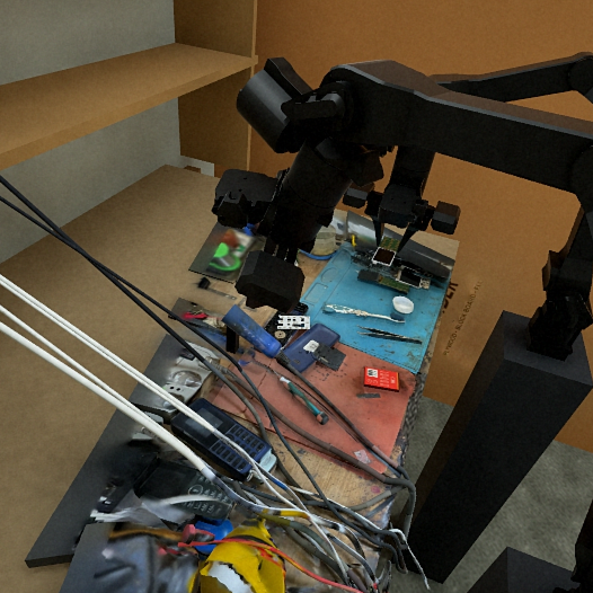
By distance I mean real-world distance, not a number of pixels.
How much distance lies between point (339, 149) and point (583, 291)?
0.508m

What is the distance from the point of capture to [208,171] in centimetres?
145.1

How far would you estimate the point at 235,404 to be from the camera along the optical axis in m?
0.621

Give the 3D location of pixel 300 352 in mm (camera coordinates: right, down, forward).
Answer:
(6, 85, 701)

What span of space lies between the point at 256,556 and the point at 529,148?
41.7cm

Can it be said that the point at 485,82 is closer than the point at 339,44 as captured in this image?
Yes

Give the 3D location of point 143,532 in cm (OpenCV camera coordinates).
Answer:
(-14.6, 22.5, 43.9)

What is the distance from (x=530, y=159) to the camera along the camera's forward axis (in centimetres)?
28.9

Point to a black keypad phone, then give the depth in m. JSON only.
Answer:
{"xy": [184, 489], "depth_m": 0.511}

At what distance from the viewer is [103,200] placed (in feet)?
3.337

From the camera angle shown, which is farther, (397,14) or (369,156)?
(397,14)

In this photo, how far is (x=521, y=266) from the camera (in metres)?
1.322

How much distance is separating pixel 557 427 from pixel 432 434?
2.743 ft

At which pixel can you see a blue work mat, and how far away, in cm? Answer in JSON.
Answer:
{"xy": [342, 281], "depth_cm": 87.2}

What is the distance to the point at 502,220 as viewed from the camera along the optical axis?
4.156ft

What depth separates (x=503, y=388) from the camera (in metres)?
0.795

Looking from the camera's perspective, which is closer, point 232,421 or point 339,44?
point 232,421

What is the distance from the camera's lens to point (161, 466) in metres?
0.532

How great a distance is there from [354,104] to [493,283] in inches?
46.63
